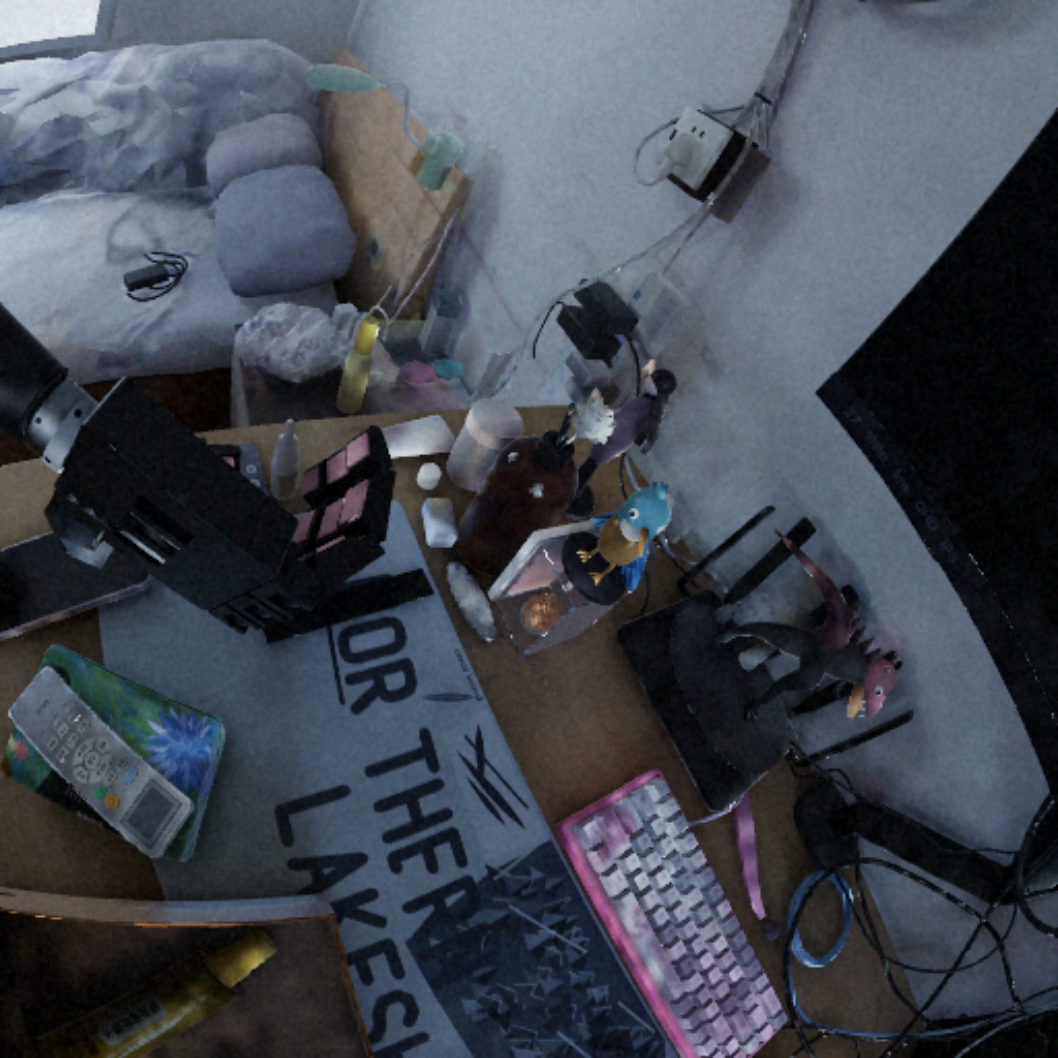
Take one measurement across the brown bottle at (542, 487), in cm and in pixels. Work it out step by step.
Actual size: about 7.3 cm
Endpoints: (496, 456), (570, 506)
Apparent size = sqrt((570 - 496)^2 + (506 - 456)^2) = 89 px
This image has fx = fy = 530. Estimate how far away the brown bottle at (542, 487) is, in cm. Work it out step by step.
Depth = focal length * actual size / apparent size = 530 * 7.3 / 89 = 43.5 cm
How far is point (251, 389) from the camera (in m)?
0.80
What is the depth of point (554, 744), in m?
0.43
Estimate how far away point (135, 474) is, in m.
0.21
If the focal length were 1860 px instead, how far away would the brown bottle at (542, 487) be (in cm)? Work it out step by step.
Depth = focal length * actual size / apparent size = 1860 * 7.3 / 89 = 152.6 cm
